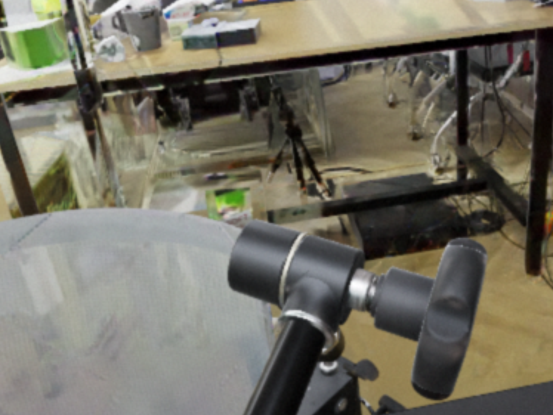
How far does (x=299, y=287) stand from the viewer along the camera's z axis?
0.275 meters

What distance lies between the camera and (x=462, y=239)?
27.0 centimetres

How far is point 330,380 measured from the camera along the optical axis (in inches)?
19.32

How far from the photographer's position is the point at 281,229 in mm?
292

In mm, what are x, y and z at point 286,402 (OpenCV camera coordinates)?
(5, 78, 245)

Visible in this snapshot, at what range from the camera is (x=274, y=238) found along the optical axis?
0.286m

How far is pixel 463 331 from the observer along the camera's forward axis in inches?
9.33

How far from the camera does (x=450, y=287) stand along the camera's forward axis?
9.43 inches

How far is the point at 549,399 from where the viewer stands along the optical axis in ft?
1.577

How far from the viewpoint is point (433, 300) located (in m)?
0.242

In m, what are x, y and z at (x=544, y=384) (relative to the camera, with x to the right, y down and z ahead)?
(0.225, 0.150, 0.495)
